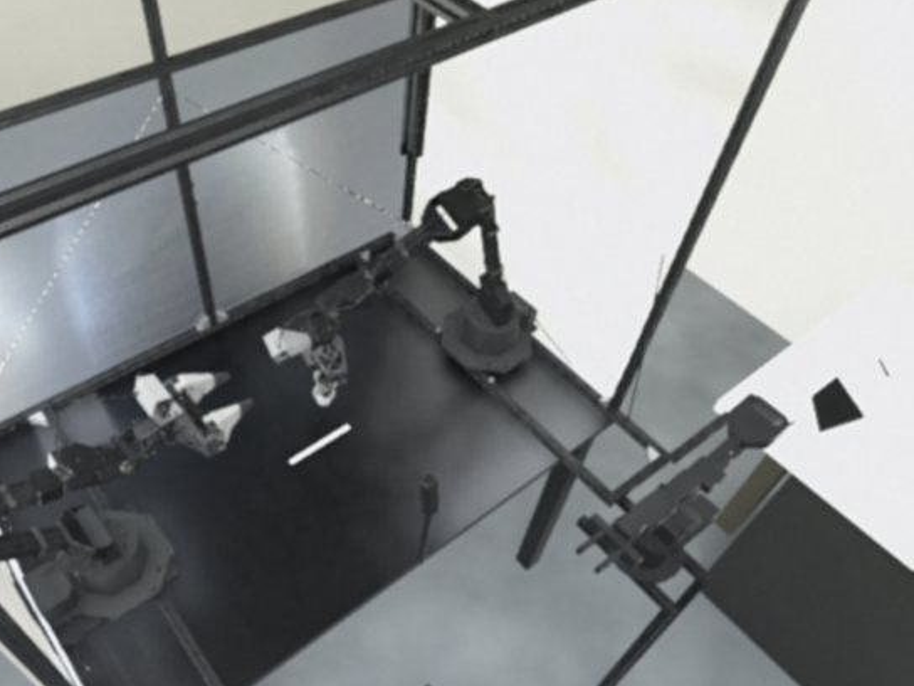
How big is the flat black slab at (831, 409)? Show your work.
Physical span ≈ 9.4 cm
Edge pixels: (819, 390), (842, 425)
Span in pixels = √((842 − 819)² + (425 − 390)²) = 42 px
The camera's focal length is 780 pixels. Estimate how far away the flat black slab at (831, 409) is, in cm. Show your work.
Distance = focal length × physical span / span in pixels = 780 × 9.4 / 42 = 174.6 cm
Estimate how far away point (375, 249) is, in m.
2.00
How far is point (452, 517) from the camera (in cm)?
154.0
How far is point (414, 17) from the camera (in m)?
0.77
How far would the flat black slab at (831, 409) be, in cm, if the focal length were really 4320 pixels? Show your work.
Distance = focal length × physical span / span in pixels = 4320 × 9.4 / 42 = 966.9 cm
